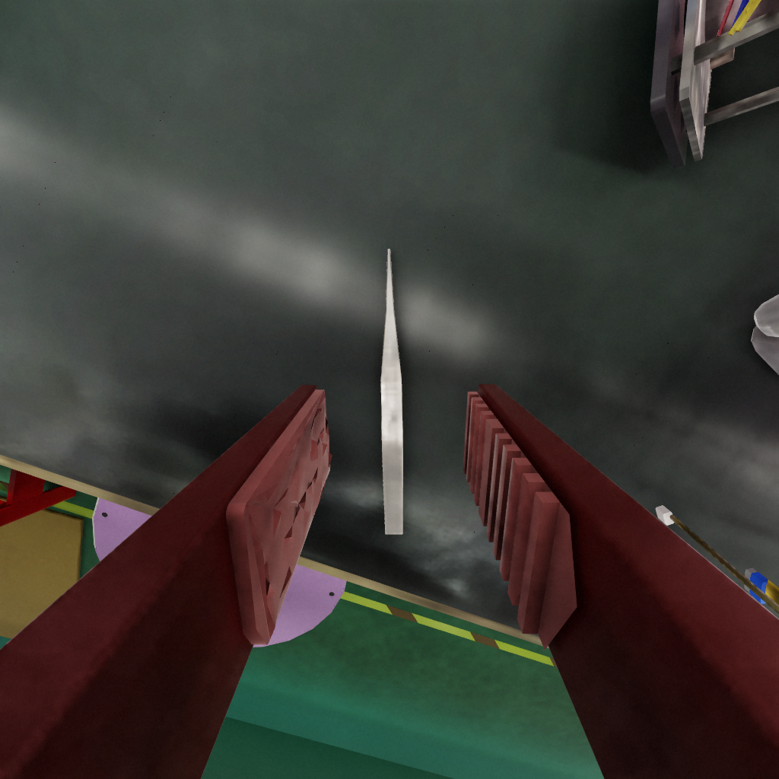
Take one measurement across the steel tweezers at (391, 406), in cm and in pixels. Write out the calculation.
Physical size ≈ 12.3 cm
Edge pixels: (388, 248), (394, 533)
Apparent size = sqrt((394 - 388)^2 + (533 - 248)^2) = 285 px
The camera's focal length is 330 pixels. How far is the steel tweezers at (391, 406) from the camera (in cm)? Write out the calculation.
Distance from the camera = focal length * physical size / apparent size = 330 * 12.3 / 285 = 14.2 cm
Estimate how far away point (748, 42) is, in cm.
10.2
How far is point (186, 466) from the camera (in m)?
0.150
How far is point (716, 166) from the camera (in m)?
0.112
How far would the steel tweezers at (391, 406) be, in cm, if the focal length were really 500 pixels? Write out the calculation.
Distance from the camera = focal length * physical size / apparent size = 500 * 12.3 / 285 = 21.6 cm
